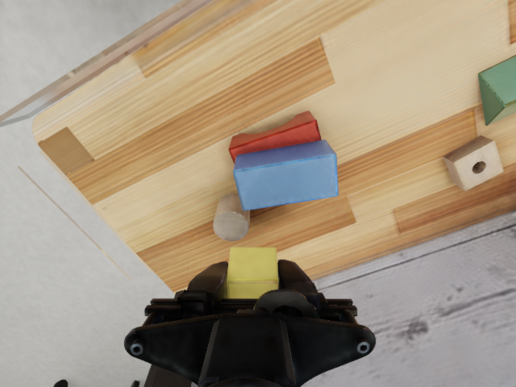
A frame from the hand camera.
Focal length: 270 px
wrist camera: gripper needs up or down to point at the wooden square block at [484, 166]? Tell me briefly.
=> Looks like up.
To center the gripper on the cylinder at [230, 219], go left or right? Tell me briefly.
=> Hmm, left.
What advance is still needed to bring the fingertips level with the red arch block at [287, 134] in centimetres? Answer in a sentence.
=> That'd be 1.0 cm.
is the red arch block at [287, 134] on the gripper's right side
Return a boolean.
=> True
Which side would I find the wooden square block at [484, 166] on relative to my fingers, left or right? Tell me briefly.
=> Right for the wooden square block at [484, 166].
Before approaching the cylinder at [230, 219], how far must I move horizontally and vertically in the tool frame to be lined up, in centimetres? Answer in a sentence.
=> The in-plane displacement from the gripper axis to the cylinder at [230, 219] amounts to 1.8 cm left and 2.8 cm up.
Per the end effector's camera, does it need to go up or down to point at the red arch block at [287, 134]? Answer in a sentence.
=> Go up to aim at the red arch block at [287, 134].
